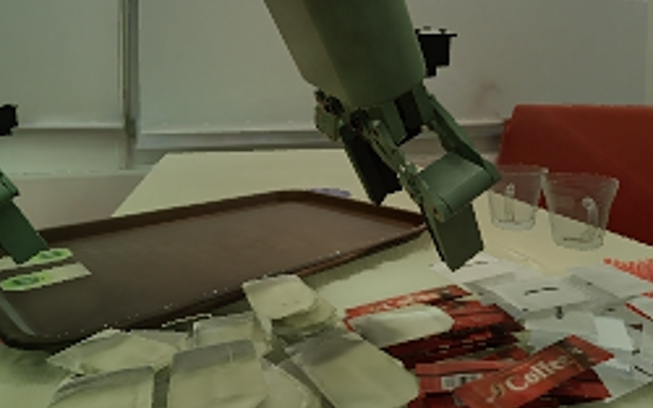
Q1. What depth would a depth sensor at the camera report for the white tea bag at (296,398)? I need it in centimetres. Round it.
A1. 23 cm.

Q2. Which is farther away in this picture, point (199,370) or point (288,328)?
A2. Point (288,328).

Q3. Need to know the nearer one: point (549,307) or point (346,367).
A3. Point (346,367).

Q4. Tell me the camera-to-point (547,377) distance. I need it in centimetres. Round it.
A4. 24 cm.

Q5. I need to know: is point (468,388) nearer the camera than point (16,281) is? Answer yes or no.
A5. Yes.

